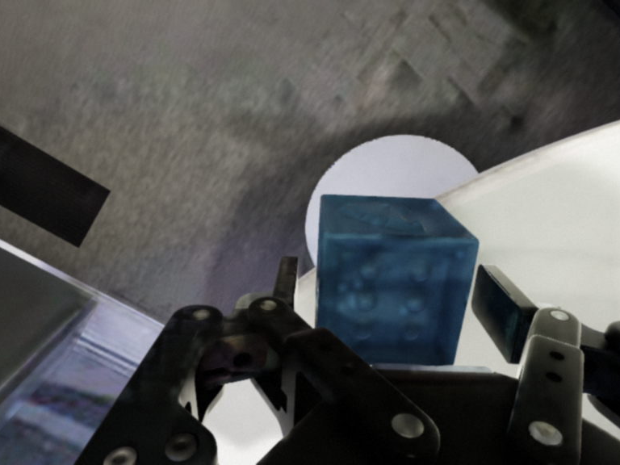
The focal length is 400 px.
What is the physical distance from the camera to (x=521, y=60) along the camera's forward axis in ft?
3.742

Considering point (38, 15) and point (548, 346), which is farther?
point (38, 15)

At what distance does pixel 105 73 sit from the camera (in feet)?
3.830

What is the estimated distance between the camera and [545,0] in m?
1.088

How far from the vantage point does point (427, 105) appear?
3.893ft

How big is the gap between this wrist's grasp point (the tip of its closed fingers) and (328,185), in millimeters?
1102

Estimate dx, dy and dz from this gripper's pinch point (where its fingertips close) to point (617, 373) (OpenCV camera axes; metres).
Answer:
(0.056, 0.022, -0.061)

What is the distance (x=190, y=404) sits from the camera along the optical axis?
9.6cm

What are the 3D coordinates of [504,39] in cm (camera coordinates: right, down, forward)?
(55.0, -54.4, 112.2)

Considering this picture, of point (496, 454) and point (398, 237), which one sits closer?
point (496, 454)

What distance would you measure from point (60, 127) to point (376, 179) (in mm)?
963

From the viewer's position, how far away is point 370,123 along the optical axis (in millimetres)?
1207

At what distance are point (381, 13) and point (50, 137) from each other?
1032 millimetres

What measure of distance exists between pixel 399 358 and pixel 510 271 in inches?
3.37

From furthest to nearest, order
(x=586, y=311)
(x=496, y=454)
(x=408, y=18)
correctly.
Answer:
(x=408, y=18)
(x=586, y=311)
(x=496, y=454)

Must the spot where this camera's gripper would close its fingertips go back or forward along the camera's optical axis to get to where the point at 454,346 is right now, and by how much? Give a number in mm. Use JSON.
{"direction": "back", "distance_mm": 21}

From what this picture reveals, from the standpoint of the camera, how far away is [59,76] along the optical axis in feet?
3.843

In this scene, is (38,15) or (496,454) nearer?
(496,454)

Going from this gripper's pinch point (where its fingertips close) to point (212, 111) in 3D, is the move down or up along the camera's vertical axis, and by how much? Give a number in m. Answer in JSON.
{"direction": "up", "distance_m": 0.376}

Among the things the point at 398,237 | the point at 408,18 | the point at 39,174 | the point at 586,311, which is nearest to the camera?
the point at 398,237

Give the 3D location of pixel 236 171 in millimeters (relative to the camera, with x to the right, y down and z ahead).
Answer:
(-228, -189, 1262)

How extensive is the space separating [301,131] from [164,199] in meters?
0.487

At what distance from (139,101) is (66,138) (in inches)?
10.08

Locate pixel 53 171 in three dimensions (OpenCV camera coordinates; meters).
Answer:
(-0.789, -0.188, 1.267)

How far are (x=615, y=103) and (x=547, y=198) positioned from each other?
1.325m

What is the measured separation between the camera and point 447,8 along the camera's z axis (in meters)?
1.098

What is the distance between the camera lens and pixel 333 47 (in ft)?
3.725
